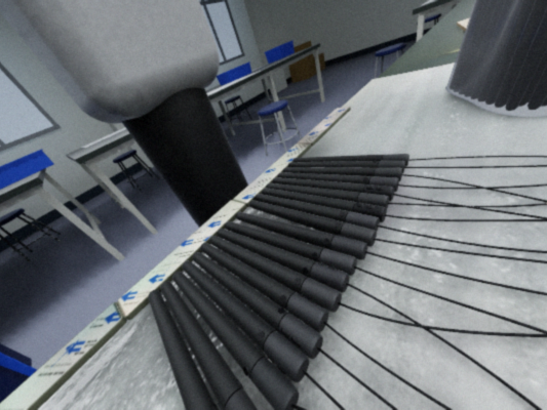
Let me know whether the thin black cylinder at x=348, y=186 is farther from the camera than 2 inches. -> Yes
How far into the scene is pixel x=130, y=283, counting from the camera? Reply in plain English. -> Pixel x=130, y=283 sits 50.8 inches from the camera.
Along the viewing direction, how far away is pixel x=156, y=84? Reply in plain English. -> In this image, the depth of pixel x=156, y=84 is roughly 8.7 inches.
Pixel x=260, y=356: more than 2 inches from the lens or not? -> Yes
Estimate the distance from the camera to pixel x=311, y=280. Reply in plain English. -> The depth at pixel x=311, y=280 is 3.9 inches.
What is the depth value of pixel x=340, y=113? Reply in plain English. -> The camera is separated from pixel x=340, y=113 by 11.3 inches.
